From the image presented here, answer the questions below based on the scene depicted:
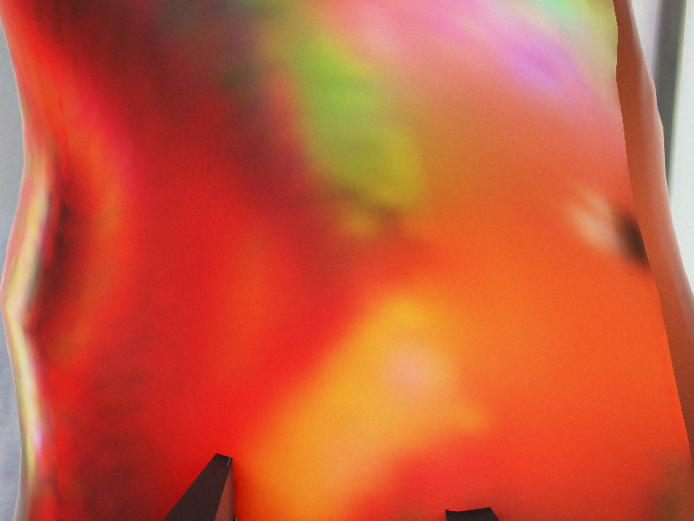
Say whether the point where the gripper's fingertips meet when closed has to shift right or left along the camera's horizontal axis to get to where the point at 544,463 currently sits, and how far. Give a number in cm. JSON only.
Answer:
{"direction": "right", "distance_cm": 2.5}

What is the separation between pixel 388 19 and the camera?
103 millimetres

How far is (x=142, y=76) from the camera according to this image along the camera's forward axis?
10.9cm

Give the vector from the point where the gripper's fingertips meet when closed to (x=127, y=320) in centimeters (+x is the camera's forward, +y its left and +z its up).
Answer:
(0.1, 2.9, 1.8)

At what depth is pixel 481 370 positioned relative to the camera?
91 millimetres

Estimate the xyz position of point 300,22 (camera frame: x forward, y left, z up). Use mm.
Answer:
(100, 6, 31)

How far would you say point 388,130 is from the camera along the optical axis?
0.099 meters

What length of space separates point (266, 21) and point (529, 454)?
0.063 m

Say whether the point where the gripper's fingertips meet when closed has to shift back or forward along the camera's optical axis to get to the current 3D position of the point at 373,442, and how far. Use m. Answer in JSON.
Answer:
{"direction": "back", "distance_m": 0.018}

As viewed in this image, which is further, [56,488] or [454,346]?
[56,488]

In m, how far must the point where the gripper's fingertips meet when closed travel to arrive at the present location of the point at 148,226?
0.041

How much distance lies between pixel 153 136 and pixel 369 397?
0.161ft

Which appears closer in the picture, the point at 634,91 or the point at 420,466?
the point at 420,466

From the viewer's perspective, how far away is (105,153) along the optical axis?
113 mm

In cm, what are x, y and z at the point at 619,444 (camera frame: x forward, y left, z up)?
(9.5, -3.4, -2.3)

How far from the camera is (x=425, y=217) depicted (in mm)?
96

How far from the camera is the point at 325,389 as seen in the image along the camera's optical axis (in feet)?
0.303

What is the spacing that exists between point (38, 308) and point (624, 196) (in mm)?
87

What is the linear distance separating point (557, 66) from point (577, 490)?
5.8 centimetres

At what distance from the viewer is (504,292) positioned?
0.095 m

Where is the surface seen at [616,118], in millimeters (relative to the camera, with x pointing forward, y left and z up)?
(111, -39, 21)

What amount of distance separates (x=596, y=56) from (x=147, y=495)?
89mm

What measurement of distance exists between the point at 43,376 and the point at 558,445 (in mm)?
73

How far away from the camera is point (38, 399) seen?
115 mm
